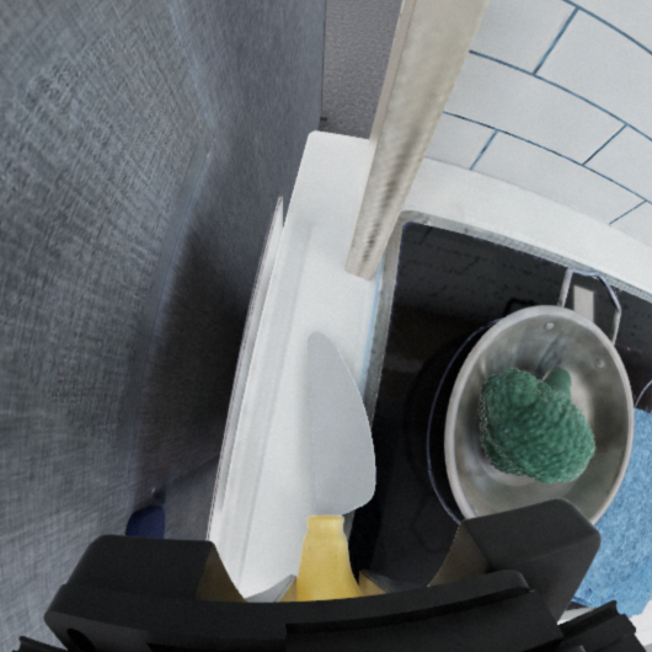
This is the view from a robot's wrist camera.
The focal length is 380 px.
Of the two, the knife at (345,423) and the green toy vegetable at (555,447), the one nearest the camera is the green toy vegetable.
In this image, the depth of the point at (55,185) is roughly 11.0 centimeters.
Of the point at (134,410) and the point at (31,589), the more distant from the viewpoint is the point at (134,410).
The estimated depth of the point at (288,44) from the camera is 39.5 centimeters.
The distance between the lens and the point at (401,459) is 14.7 centimeters.
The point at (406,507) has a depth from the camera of 14.3 centimeters.
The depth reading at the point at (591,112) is 11.3 centimeters.
